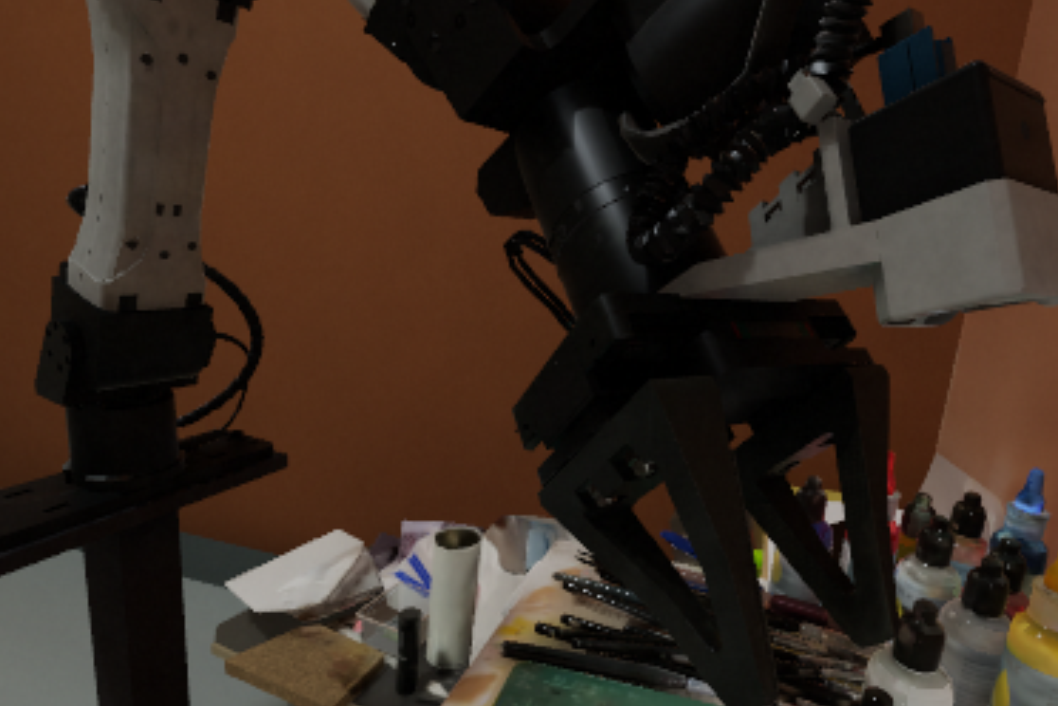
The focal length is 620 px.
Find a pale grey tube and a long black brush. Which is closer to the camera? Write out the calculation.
Pale grey tube: at (456, 587), depth ≈ 95.6 cm
Long black brush: at (638, 670), depth ≈ 33.1 cm
Comparison: 33.1 < 95.6
Closer: long black brush
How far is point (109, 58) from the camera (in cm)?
34.9
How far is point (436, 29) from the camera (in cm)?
21.9
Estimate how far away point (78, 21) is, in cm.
133.3
